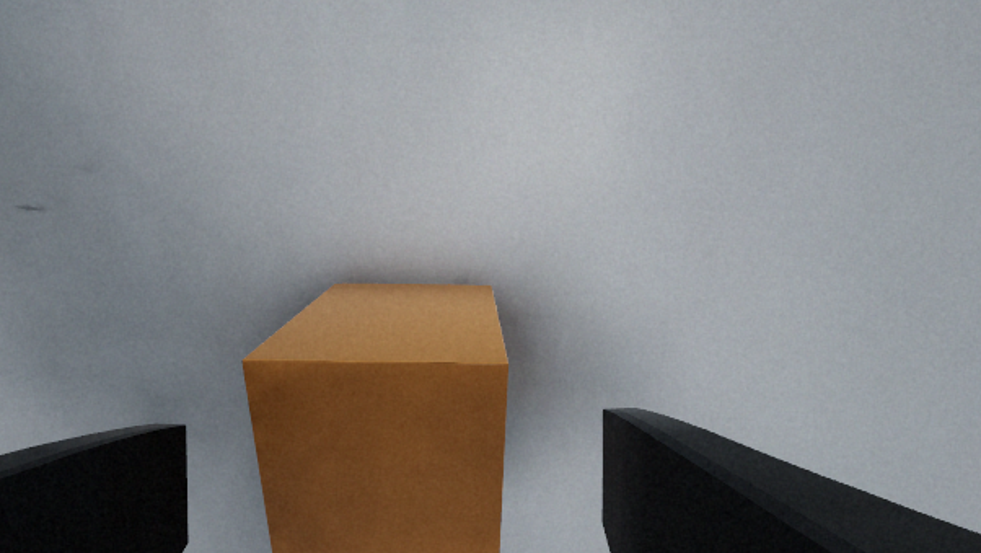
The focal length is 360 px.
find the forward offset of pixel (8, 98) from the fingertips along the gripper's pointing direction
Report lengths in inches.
0.9 in
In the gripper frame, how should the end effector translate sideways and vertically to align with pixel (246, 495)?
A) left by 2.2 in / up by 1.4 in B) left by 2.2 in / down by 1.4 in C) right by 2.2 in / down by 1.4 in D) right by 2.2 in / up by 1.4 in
B) left by 2.2 in / down by 1.4 in
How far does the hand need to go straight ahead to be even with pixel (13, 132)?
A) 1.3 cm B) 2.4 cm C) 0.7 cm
B) 2.4 cm
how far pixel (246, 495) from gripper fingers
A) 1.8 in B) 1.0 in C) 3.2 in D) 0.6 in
C) 3.2 in
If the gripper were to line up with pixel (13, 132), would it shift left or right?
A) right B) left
B) left
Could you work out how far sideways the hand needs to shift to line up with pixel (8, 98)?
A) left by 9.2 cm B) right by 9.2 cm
A) left by 9.2 cm
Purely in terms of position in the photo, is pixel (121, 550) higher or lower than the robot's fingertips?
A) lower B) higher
A) lower
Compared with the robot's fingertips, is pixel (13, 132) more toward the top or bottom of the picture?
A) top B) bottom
A) top
